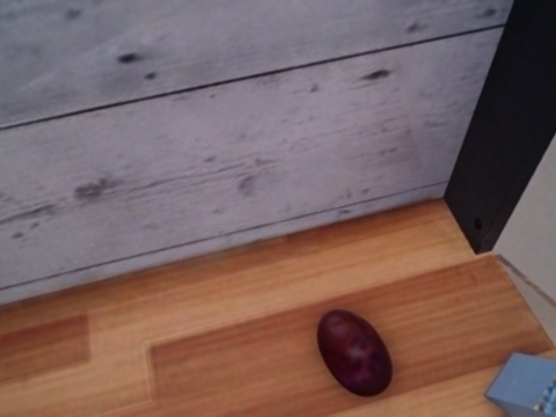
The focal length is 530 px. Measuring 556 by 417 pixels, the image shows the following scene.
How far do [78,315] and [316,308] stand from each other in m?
0.13

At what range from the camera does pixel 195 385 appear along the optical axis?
0.27m

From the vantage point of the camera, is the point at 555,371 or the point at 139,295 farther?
the point at 139,295

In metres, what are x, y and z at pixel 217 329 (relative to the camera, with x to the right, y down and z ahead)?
(-0.033, 0.065, 0.285)

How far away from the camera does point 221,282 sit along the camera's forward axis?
303 mm

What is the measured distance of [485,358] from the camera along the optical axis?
27.4cm

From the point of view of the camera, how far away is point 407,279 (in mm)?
302

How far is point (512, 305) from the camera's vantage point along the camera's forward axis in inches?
11.49

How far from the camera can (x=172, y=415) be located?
0.26 m

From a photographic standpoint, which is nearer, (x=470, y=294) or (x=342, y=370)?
(x=342, y=370)

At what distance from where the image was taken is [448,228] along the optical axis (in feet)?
1.06

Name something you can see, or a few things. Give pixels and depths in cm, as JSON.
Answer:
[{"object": "blue block", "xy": [521, 394], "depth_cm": 24.9}, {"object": "dark red egg", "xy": [349, 341], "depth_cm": 26.4}]

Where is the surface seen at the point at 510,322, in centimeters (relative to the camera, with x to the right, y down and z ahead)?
(12.2, 6.0, 28.6)

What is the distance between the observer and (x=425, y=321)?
0.29m

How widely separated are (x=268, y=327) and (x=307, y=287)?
0.03 m

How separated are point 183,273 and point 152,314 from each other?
0.03 meters

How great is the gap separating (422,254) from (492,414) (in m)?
0.09

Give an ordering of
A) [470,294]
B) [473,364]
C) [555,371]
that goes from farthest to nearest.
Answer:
[470,294], [473,364], [555,371]
